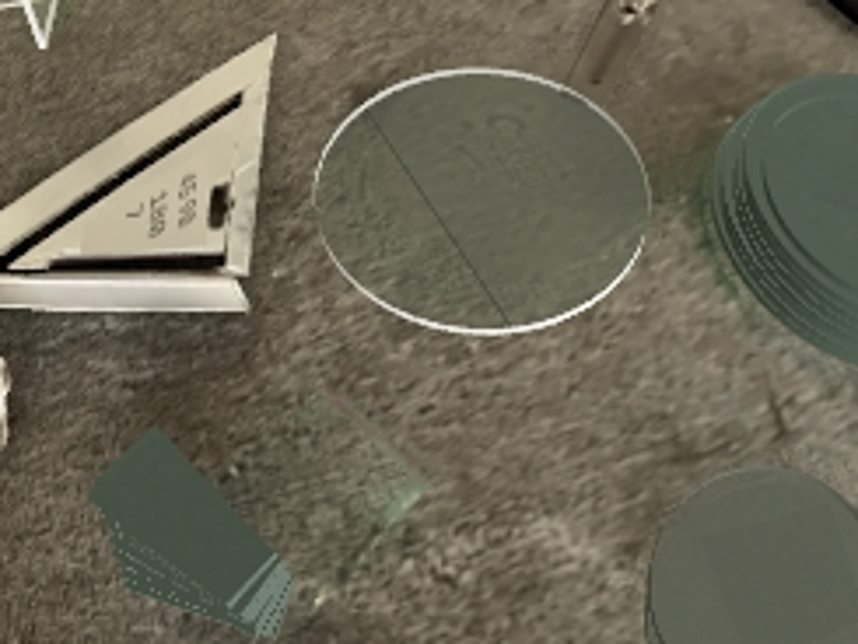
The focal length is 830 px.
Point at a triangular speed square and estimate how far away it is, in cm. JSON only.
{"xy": [197, 187], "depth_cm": 41.2}
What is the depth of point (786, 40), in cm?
49.1
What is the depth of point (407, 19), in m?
0.506
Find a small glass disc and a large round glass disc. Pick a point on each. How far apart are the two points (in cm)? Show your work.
Small glass disc: at (793, 610), depth ≈ 26.5 cm
Large round glass disc: at (506, 187), depth ≈ 41.3 cm
Offset across the image ≈ 19.0 cm
Depth offset = 41.3 − 26.5 = 14.8 cm
Distance = √(offset across the image² + depth offset²) = √(19.0² + 14.8²) = 24.1 cm
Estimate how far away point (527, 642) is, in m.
0.280
